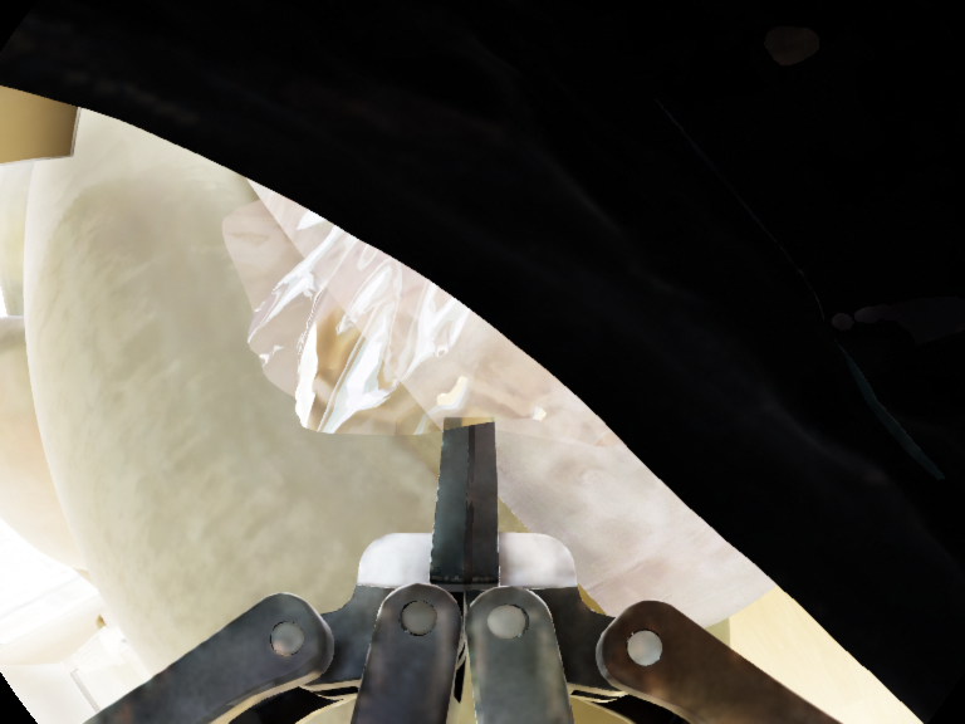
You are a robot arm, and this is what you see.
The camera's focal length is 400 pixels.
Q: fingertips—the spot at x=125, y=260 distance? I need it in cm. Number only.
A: 19.0
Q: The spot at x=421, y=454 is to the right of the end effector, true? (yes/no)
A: No.
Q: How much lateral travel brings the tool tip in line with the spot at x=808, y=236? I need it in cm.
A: 8.1 to the right
